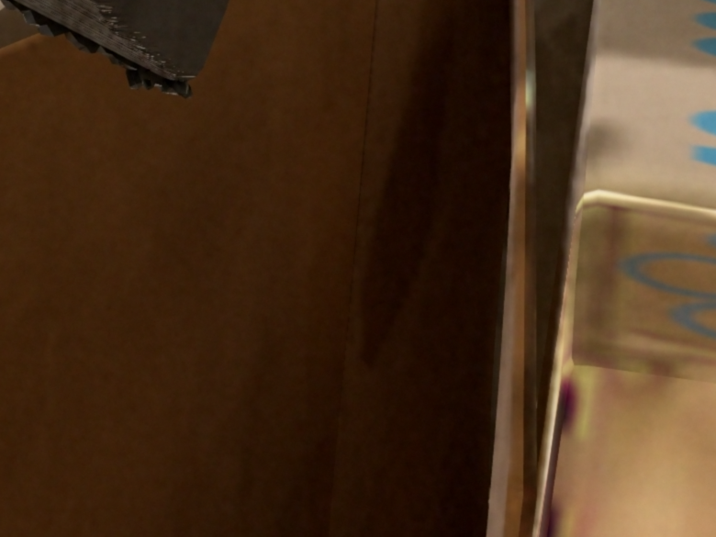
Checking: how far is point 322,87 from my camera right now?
18.8 in
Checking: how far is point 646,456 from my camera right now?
11.3 in
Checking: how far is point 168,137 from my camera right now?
16.2 in
